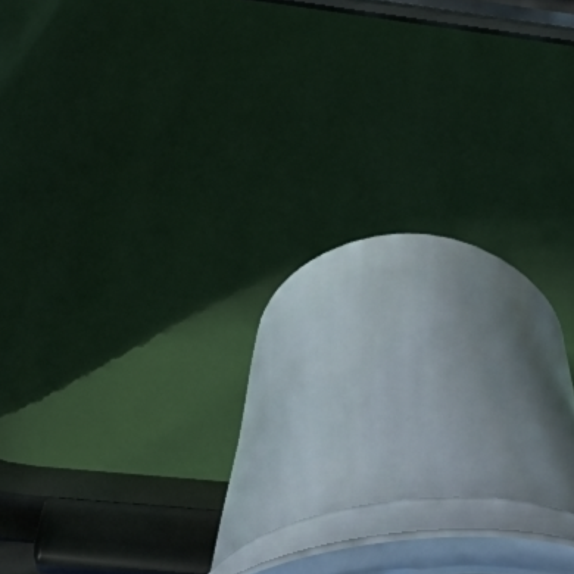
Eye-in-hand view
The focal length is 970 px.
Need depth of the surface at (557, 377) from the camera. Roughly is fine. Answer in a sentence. Seen from the camera, the surface at (557, 377) lies at a depth of 4 inches.
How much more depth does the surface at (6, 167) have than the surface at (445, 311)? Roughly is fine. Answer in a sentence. The depth gap between the surface at (445, 311) and the farther surface at (6, 167) is 5 inches.
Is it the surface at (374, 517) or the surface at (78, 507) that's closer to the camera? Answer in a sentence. In the comparison between the surface at (374, 517) and the surface at (78, 507), the closer to the camera is the surface at (374, 517).
